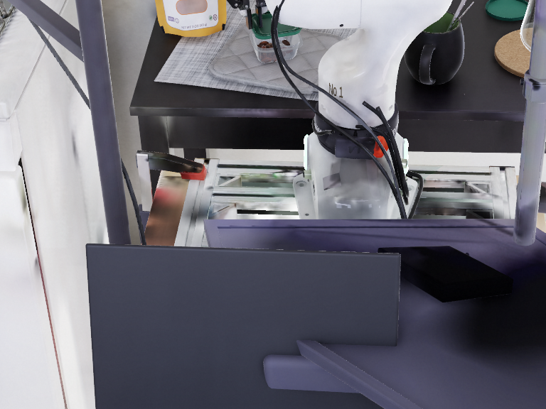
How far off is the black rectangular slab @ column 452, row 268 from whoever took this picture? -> 1.53 m
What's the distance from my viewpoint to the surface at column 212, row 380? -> 1.50 m
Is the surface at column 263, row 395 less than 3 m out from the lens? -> Yes
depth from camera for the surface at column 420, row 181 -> 1.86 m
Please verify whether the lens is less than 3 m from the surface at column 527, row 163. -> Yes
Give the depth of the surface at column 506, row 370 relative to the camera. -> 1.43 m
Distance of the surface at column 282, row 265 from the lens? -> 1.44 m
